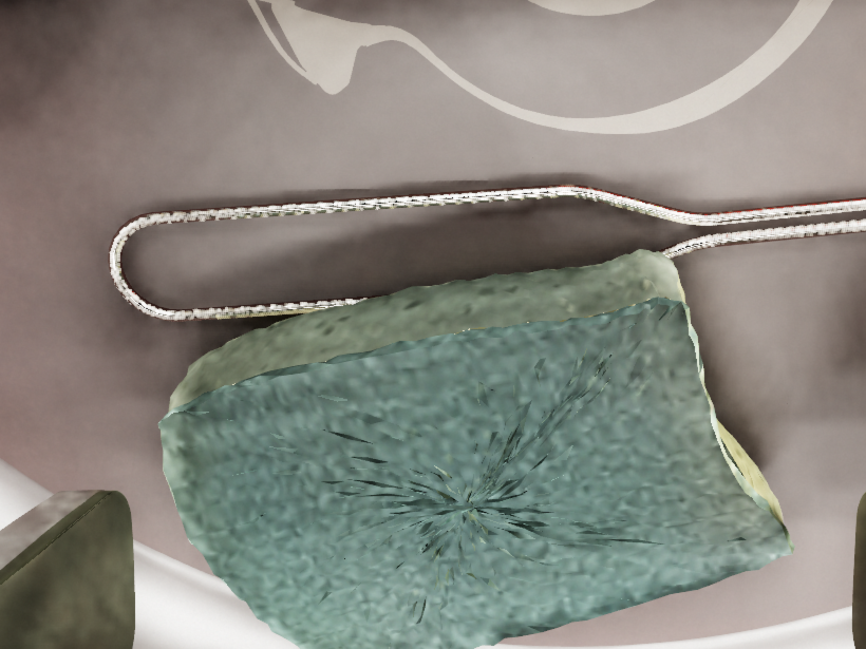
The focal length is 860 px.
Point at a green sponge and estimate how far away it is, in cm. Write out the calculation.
Location: (549, 461)
Opposite edges: (187, 537), (708, 395)
Size in the image = √((708 - 187)² + (537 - 395)²) = 540 px
Physical size ≈ 6.5 cm
Distance from the camera = focal length × physical size / size in the image = 860 × 6.5 / 540 = 10.4 cm
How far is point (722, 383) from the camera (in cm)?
11.5
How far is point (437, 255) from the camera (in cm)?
10.9
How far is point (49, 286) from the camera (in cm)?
11.3
